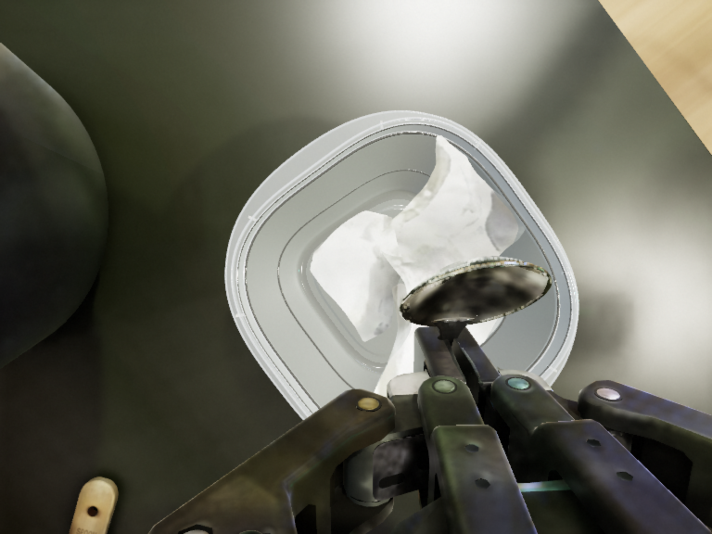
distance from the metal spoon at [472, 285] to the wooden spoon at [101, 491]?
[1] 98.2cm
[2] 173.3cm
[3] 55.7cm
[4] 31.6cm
[4] 31.6cm
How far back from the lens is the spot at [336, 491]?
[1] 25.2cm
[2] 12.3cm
[2] 12.3cm
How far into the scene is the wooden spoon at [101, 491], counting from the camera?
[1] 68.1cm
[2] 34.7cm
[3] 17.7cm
[2] 34.7cm
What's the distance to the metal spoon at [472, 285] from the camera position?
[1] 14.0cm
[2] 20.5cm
[1] 14.0cm
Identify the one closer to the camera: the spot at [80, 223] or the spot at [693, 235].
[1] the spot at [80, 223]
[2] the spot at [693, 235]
[1] the spot at [80, 223]
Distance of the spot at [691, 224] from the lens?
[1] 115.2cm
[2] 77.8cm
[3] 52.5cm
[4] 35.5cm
[4] 35.5cm
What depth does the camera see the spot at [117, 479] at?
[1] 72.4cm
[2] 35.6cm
[2] 35.6cm
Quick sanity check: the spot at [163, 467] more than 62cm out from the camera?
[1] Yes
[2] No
[2] No
